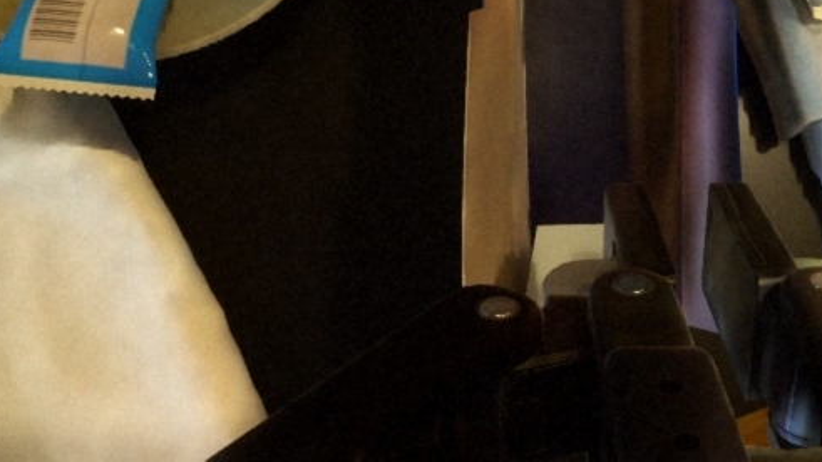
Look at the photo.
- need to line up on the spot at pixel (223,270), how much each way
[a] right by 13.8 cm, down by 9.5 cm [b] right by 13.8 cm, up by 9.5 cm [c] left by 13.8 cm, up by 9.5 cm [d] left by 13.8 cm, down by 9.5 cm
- [d] left by 13.8 cm, down by 9.5 cm
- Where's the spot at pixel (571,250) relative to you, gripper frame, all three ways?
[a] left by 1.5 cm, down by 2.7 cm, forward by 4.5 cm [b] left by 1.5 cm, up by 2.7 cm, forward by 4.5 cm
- [a] left by 1.5 cm, down by 2.7 cm, forward by 4.5 cm
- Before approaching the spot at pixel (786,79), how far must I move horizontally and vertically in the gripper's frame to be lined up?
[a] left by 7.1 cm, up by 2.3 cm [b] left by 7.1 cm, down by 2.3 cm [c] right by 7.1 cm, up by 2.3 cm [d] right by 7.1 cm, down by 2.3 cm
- [d] right by 7.1 cm, down by 2.3 cm
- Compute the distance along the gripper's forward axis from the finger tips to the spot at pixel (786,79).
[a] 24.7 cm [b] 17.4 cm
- [b] 17.4 cm
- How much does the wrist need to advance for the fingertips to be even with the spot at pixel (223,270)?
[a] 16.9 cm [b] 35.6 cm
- [a] 16.9 cm
